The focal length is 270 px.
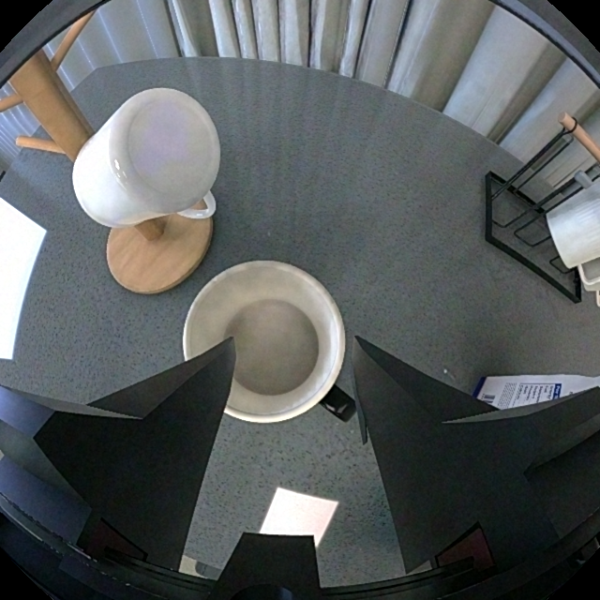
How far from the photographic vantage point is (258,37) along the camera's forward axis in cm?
31.4

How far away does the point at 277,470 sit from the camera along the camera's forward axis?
8.25 inches

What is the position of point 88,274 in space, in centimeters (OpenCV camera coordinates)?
(-24.6, -3.0, 24.3)

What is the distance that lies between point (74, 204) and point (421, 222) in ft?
1.498

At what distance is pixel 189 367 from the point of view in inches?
2.66

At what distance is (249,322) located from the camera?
0.772 feet

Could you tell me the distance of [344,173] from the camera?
0.934 ft

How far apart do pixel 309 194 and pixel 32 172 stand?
1.748ft

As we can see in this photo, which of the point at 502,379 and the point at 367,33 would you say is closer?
the point at 502,379

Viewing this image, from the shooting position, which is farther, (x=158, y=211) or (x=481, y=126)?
(x=481, y=126)

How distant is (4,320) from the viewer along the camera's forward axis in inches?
8.67

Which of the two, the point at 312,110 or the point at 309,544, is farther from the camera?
the point at 312,110

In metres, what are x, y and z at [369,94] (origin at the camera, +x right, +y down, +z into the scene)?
(0.112, -0.330, 0.331)

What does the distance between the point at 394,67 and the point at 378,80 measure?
0.040m

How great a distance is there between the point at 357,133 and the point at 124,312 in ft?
1.167

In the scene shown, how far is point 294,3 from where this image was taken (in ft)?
0.750

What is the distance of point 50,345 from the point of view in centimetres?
22.1
